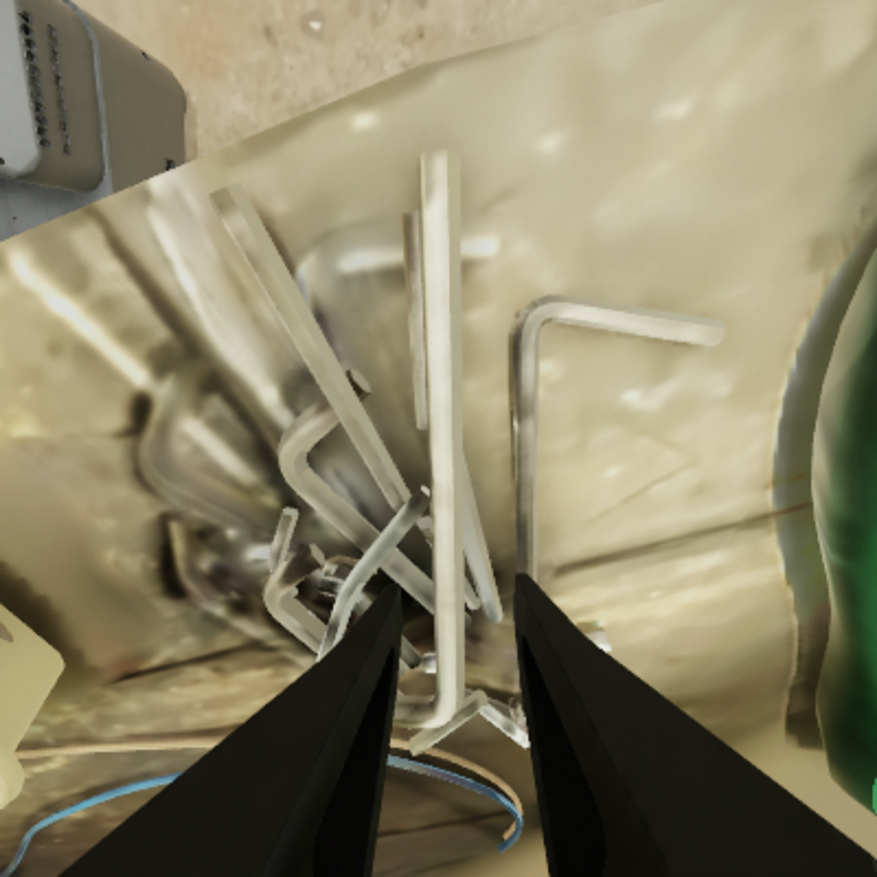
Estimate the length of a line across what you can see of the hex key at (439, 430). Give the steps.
Physical span ≈ 16.9 cm
Endpoints: (427, 727), (452, 153)
Apparent span = √((452 - 427)² + (727 - 153)²) = 575 px
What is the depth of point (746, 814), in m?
0.040
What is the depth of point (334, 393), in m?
0.108
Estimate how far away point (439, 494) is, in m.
0.112
